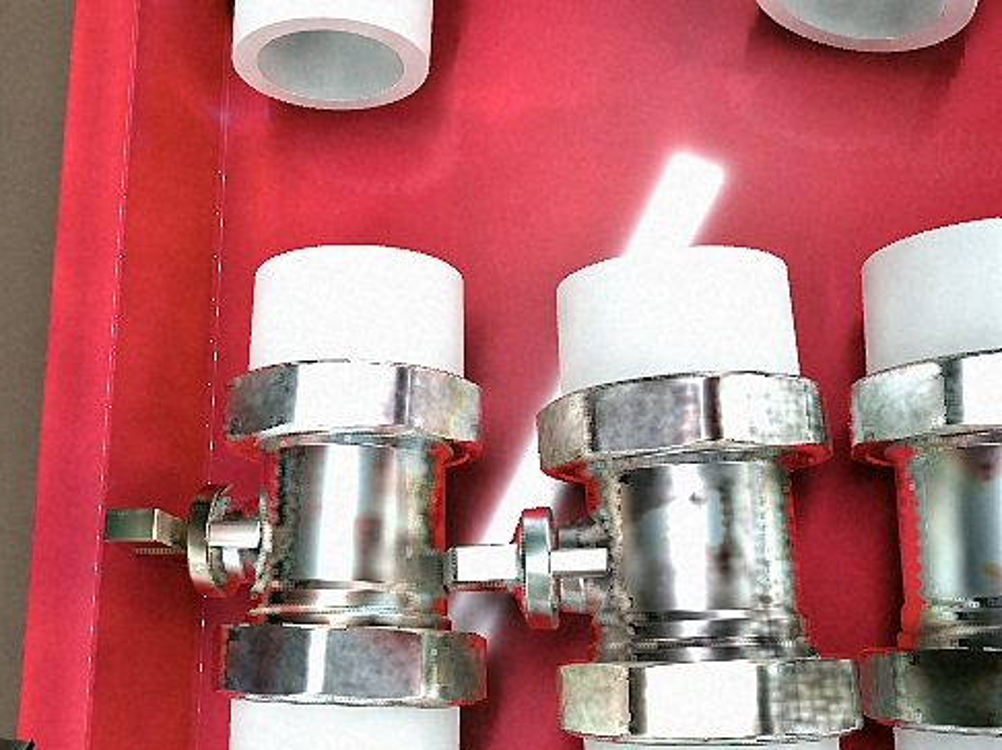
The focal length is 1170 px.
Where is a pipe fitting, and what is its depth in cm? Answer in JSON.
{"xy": [345, 551], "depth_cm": 20.1}
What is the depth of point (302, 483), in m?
0.206
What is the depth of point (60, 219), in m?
0.240
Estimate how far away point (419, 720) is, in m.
0.196
